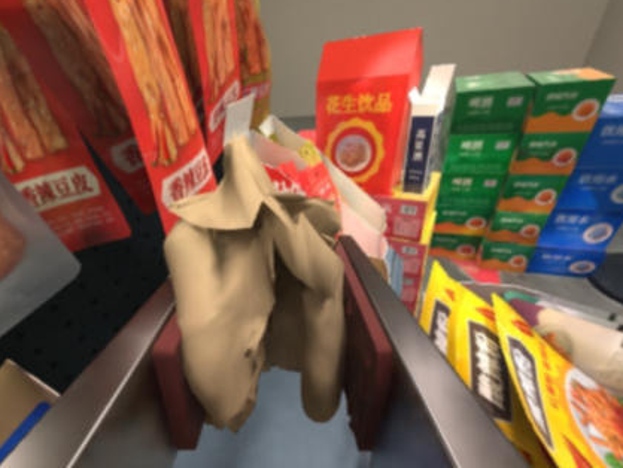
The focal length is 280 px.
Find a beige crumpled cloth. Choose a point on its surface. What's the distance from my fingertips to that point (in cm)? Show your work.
Where the fingertips would meet: at (279, 273), depth ≈ 8.0 cm
Beige crumpled cloth: at (249, 297), depth ≈ 4.4 cm
Ahead = object depth − fingertip depth = 4.4 − 8.0 = -3.6 cm
Right of the fingertips ≈ -0.4 cm
Down from the fingertips ≈ 0.3 cm
Distance = √(ahead² + right² + down²) = √((-3.6)² + (-0.4)² + 0.3²) = 3.6 cm
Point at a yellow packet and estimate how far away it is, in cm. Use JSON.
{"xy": [586, 449], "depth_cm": 19.0}
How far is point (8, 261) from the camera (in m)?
0.158
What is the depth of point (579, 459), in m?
0.183
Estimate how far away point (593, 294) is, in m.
1.356
